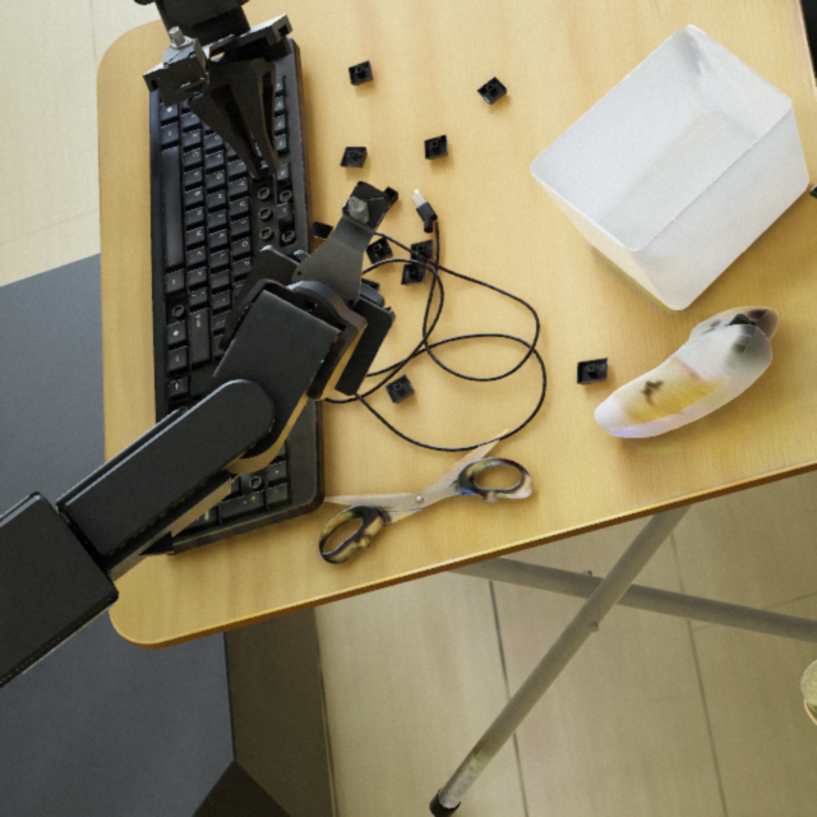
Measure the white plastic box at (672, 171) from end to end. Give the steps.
Real size: about 16.7 cm
Endpoints: (596, 247), (766, 80)
Size in the image = sqrt((766 - 596)^2 + (247 - 80)^2) = 238 px
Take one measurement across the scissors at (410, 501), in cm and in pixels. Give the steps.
Real size: about 15.1 cm
Endpoints: (320, 534), (518, 463)
Size in the image = sqrt((518 - 320)^2 + (534 - 463)^2) = 210 px
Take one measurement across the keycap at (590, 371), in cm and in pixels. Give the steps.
Real size: about 2.2 cm
Endpoints: (577, 374), (607, 369)
Size in the image = sqrt((607 - 577)^2 + (374 - 369)^2) = 30 px
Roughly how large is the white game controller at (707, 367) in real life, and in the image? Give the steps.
Real size: about 13.5 cm
Endpoints: (623, 436), (776, 312)
Size in the image = sqrt((776 - 623)^2 + (436 - 312)^2) = 197 px
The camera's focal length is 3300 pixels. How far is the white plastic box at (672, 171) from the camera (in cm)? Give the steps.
Distance = focal length * real size / size in the image = 3300 * 16.7 / 238 = 231.6 cm
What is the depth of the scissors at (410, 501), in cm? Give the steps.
Distance = focal length * real size / size in the image = 3300 * 15.1 / 210 = 237.3 cm
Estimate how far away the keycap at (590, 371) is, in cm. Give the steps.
Distance = focal length * real size / size in the image = 3300 * 2.2 / 30 = 242.0 cm
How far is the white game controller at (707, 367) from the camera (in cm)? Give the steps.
Distance = focal length * real size / size in the image = 3300 * 13.5 / 197 = 226.1 cm
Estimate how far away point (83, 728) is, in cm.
267.4
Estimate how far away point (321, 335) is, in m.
2.142
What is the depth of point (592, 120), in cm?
233.9
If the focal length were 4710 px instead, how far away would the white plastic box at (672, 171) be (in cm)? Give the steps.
Distance = focal length * real size / size in the image = 4710 * 16.7 / 238 = 330.5 cm
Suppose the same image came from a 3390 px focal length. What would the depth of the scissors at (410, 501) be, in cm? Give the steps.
Distance = focal length * real size / size in the image = 3390 * 15.1 / 210 = 243.8 cm
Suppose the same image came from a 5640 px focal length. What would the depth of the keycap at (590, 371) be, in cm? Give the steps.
Distance = focal length * real size / size in the image = 5640 * 2.2 / 30 = 413.6 cm
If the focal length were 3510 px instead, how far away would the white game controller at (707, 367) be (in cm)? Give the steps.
Distance = focal length * real size / size in the image = 3510 * 13.5 / 197 = 240.5 cm
